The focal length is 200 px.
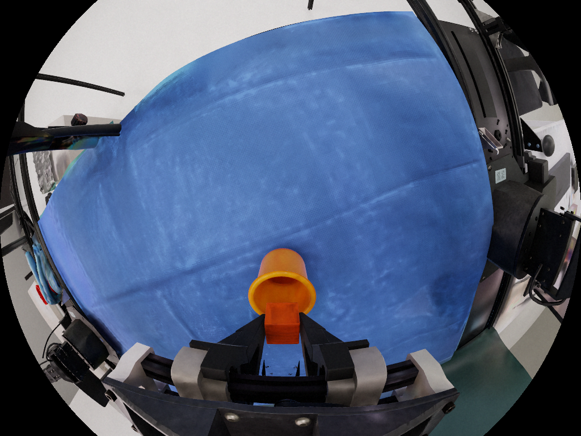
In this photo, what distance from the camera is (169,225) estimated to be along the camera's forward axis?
21.0 cm

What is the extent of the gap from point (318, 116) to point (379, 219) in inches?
5.11

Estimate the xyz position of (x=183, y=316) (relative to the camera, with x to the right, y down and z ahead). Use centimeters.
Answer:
(-16.6, 15.2, 25.4)

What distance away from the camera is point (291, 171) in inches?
7.70

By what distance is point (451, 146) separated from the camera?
16.2cm

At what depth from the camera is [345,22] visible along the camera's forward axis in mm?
143

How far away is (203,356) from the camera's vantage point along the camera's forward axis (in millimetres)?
68

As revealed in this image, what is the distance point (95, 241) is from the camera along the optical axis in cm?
21.6

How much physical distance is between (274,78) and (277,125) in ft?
0.17

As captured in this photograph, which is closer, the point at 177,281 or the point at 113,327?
the point at 177,281

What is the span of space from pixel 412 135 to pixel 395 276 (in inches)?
7.03

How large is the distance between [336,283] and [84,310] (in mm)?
580

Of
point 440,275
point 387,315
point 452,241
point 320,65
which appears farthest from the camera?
point 387,315

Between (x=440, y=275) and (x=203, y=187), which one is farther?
(x=440, y=275)

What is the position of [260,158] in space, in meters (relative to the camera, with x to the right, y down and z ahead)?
(-0.029, -0.059, 0.191)

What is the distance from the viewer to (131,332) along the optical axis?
0.913ft

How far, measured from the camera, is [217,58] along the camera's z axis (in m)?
0.16
